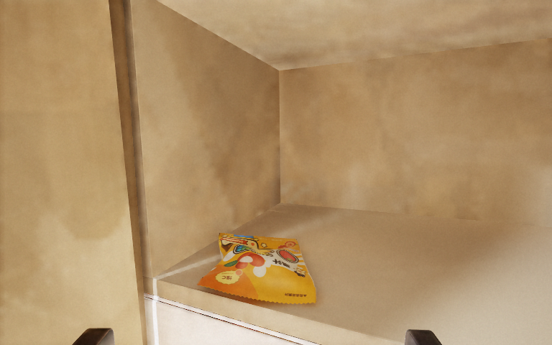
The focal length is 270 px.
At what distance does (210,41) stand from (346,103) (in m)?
0.231

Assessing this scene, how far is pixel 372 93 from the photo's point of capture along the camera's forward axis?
0.413 metres

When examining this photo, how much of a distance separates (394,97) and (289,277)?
31.9 centimetres

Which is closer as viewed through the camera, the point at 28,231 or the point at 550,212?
the point at 28,231

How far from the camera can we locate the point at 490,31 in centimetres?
30.4

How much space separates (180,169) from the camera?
0.846 feet

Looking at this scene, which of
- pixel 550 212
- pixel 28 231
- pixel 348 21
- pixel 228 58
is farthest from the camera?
pixel 550 212

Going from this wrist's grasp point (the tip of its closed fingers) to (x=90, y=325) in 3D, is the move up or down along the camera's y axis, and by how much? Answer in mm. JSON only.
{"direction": "down", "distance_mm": 45}

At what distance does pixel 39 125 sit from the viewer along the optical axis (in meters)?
0.143

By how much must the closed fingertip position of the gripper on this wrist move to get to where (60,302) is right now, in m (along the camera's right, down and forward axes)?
(-0.120, 0.022, 0.062)

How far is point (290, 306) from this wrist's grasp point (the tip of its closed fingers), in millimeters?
107

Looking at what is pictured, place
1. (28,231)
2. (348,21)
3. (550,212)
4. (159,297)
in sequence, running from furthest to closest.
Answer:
(550,212) > (348,21) > (159,297) > (28,231)

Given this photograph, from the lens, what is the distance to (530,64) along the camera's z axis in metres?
0.337

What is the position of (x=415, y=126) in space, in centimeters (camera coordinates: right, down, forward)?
(20.5, -6.7, 39.5)

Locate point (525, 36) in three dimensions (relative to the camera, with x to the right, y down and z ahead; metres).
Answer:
(0.295, -0.161, 0.319)

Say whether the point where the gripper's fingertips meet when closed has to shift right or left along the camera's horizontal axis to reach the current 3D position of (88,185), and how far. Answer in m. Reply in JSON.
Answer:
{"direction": "left", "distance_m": 0.112}

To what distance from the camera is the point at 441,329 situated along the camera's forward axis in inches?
6.57

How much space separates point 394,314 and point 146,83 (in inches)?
9.95

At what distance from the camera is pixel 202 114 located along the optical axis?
284 millimetres

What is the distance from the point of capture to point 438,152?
388mm

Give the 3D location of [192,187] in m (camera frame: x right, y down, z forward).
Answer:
(-0.085, 0.015, 0.274)

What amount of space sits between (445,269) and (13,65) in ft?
1.093

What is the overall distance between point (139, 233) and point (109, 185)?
0.064 m

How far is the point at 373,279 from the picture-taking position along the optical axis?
0.744ft

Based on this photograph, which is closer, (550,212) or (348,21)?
(348,21)

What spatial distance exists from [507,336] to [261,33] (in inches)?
12.86

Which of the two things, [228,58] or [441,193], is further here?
[441,193]
